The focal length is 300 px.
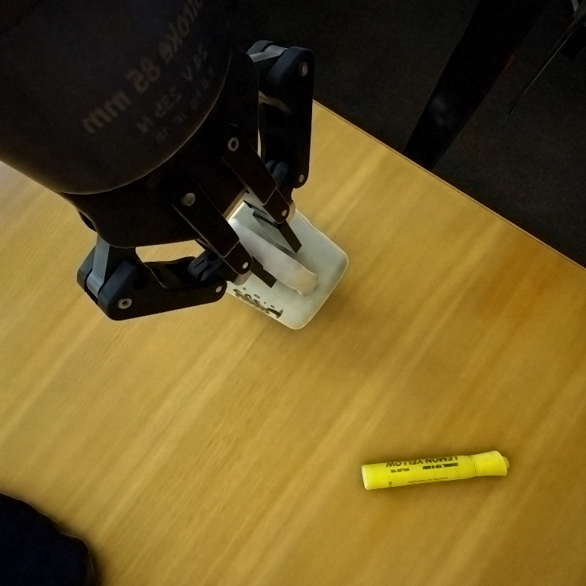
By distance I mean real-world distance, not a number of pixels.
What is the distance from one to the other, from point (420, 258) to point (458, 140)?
41.71 inches

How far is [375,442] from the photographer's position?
273mm

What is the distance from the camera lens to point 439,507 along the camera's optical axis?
0.26 m

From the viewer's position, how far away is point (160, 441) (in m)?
0.28

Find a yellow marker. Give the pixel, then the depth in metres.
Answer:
(387, 475), 0.252 metres

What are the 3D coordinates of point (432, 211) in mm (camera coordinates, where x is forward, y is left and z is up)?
(301, -139, 81)

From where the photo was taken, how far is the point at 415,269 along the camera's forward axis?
11.56 inches

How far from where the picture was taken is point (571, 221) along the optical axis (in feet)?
3.38

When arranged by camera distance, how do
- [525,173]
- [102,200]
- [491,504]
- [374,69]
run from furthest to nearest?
[374,69]
[525,173]
[491,504]
[102,200]

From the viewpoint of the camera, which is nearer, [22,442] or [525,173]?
[22,442]

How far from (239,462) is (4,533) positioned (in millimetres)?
195

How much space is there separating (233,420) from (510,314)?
278 mm

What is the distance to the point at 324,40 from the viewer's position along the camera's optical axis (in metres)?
1.17

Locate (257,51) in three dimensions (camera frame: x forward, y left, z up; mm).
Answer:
(126, 15, 101)

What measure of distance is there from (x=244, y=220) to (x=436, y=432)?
24.8 cm

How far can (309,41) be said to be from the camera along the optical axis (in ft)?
3.86

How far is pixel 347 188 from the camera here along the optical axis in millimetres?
309

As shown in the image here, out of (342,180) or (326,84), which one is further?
(326,84)
